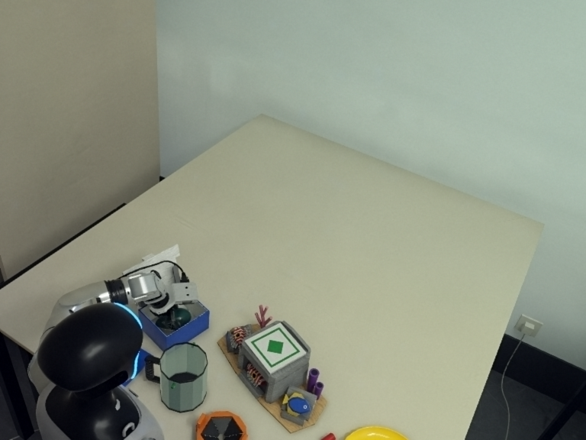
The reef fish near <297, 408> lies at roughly four feet from the camera.
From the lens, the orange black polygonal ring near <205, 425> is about four feet away.
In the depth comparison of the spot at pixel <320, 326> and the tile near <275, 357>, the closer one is the tile near <275, 357>.
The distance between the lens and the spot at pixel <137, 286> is four feet.
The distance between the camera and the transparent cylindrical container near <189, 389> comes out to four feet.
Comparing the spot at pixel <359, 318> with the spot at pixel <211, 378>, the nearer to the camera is the spot at pixel <211, 378>.
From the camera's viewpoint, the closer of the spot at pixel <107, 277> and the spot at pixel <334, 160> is the spot at pixel <107, 277>.
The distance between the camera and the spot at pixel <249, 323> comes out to five feet.
